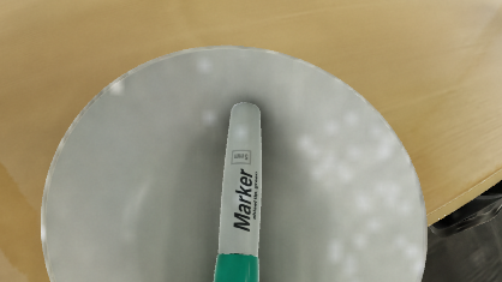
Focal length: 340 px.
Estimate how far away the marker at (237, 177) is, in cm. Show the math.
True size: about 2.0 cm
Edges: (223, 177), (261, 179)
Apparent size = sqrt((261 - 223)^2 + (179 - 177)^2) = 38 px
Distance from the camera = focal length * true size / apparent size = 340 * 2.0 / 38 = 17.9 cm
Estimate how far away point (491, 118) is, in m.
0.246
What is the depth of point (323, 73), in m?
0.168
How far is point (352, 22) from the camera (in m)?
0.287
